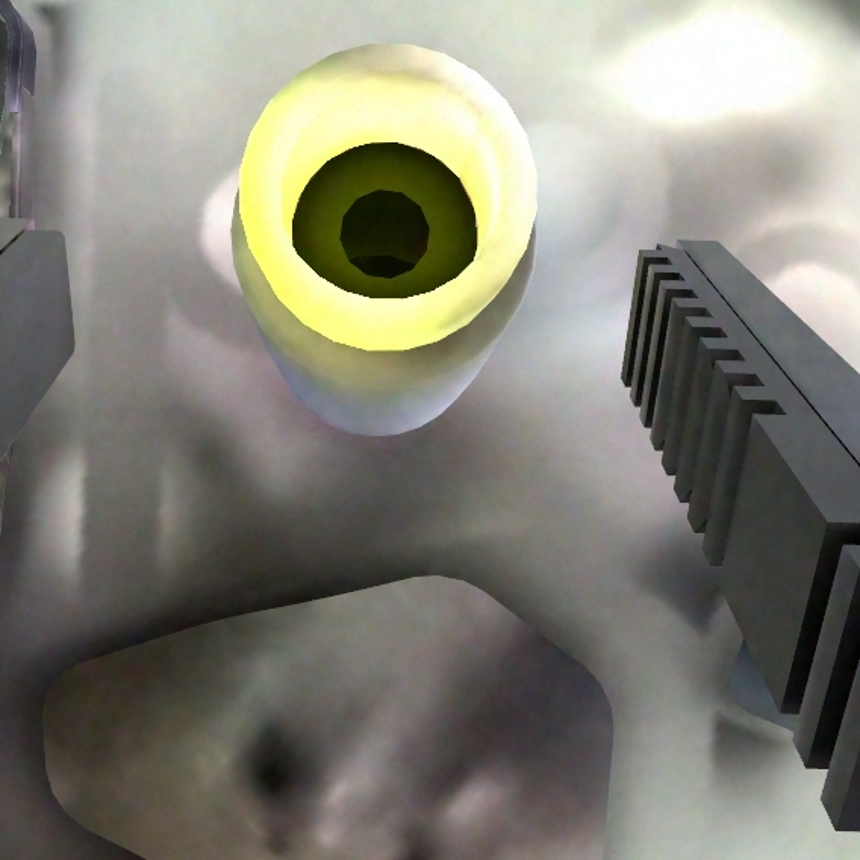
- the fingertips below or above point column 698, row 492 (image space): above
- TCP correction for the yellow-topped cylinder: left: 0.3 centimeters, then up: 0.6 centimeters
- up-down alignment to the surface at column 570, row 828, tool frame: down: 11.1 centimeters
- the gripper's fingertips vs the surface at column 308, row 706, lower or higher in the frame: higher
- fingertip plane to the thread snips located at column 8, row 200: 10.2 centimeters
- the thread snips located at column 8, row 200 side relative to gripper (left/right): left
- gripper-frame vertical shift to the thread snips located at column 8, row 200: down: 1.8 centimeters
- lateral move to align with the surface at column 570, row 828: right: 3.5 centimeters
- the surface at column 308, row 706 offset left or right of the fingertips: left: 0.9 centimeters
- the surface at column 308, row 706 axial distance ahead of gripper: 4.6 centimeters
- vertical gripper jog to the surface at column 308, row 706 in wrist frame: down: 8.7 centimeters
